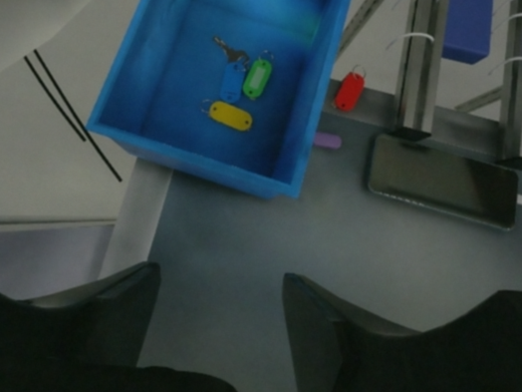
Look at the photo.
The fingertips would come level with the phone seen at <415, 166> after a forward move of 0.199m.
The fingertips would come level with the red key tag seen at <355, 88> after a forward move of 0.260m.
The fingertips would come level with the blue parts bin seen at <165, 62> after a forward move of 0.262m.
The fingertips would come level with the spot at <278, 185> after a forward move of 0.093m.
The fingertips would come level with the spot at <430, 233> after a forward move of 0.157m.
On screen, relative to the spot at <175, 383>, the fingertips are higher.
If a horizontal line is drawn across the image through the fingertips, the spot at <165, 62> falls above it.
